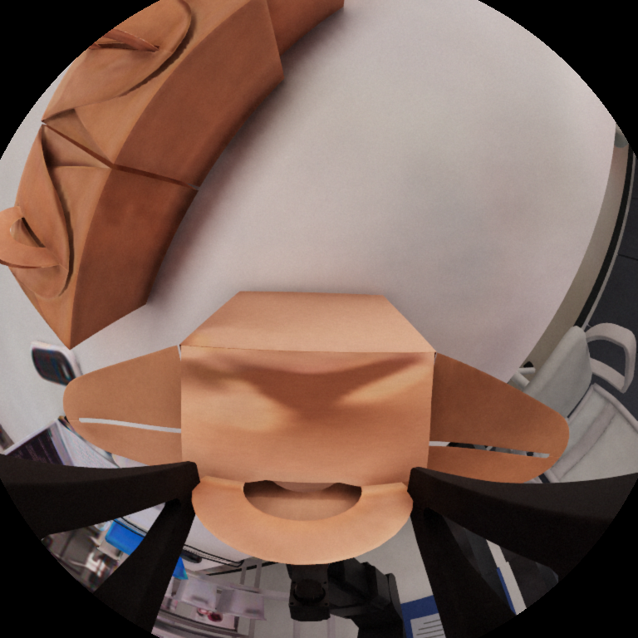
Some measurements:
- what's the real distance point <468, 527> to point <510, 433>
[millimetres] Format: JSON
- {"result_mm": 78}
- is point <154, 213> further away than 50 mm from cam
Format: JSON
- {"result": true}
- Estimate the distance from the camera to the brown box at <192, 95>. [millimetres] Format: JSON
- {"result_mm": 64}
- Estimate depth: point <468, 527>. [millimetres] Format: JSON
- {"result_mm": 30}
